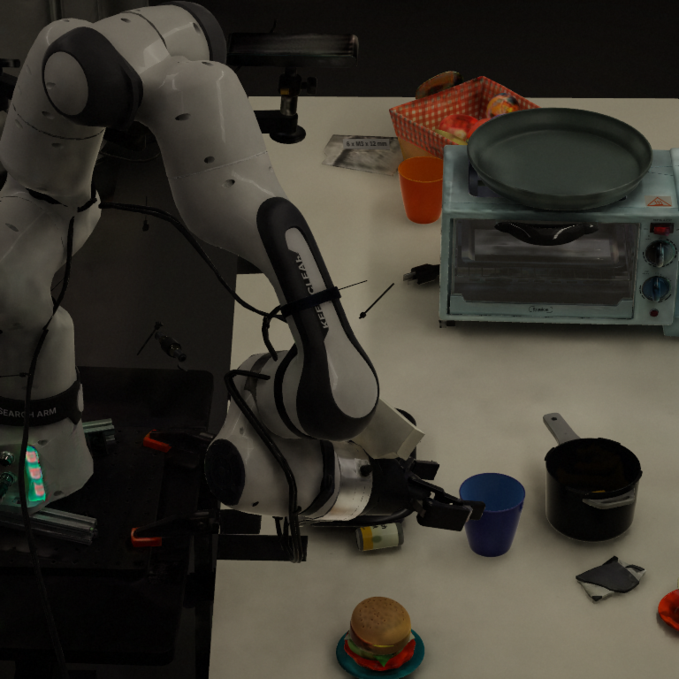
what is distance of the small can @ (365, 541) to the camera
I need it in m. Return JSON. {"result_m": 2.76}
Of the blue cup @ (500, 536) and the grey pan @ (509, 147), is the latter farther from the camera? Return JSON. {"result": true}
Measure the blue cup @ (500, 536) to the small can @ (365, 541), straight line. I need it in m. Return JSON. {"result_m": 0.16}
Depth of point (344, 198) minus depth of the black pot @ (598, 514) in m? Return JSON. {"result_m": 0.75}
Give me the range from the camera to the toy hamburger @ (407, 656). I need it in m. Return JSON. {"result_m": 2.58}
